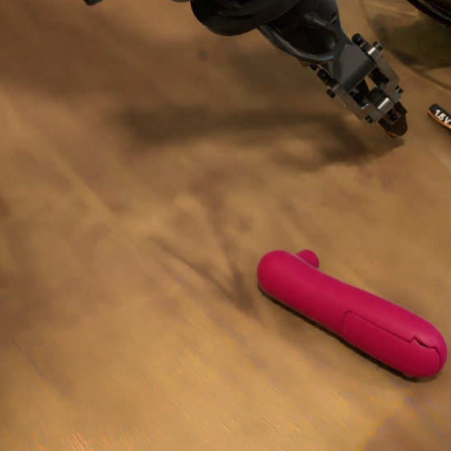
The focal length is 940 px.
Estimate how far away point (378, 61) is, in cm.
58.0
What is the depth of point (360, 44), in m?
0.58
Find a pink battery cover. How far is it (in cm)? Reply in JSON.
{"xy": [420, 355], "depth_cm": 54.0}
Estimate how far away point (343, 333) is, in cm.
56.7
